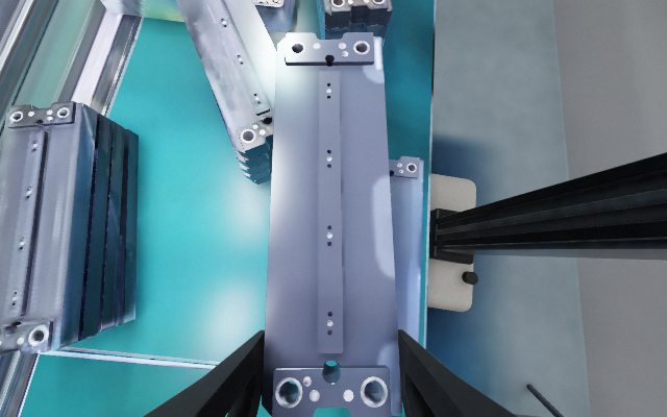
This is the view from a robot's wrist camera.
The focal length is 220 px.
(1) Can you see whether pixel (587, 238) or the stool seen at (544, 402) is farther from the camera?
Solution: The stool seen at (544, 402).
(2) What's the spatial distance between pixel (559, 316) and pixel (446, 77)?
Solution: 1165 mm.
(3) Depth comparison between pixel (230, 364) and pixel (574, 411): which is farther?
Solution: Pixel (574, 411).
